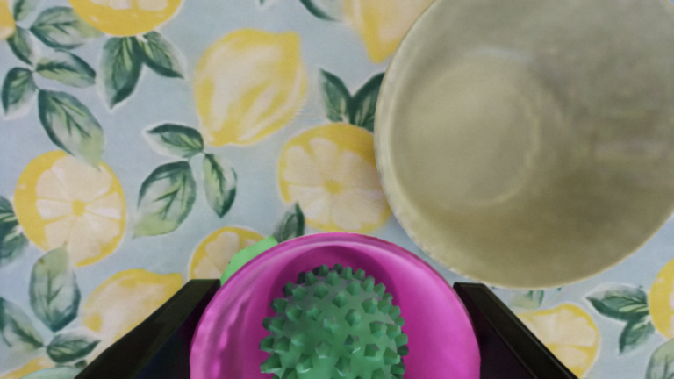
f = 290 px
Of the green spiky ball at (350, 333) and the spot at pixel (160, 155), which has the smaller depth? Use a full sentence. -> Comparing the green spiky ball at (350, 333) and the spot at pixel (160, 155), the smaller distance from the camera belongs to the green spiky ball at (350, 333).
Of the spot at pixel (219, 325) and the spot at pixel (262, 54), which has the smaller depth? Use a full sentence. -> Comparing the spot at pixel (219, 325) and the spot at pixel (262, 54), the smaller distance from the camera belongs to the spot at pixel (219, 325).
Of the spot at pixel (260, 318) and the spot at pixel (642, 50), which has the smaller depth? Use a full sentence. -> Comparing the spot at pixel (260, 318) and the spot at pixel (642, 50), the smaller distance from the camera belongs to the spot at pixel (260, 318).
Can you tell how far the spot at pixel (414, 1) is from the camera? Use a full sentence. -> Along the camera's viewing axis, the spot at pixel (414, 1) is 18.0 cm out.
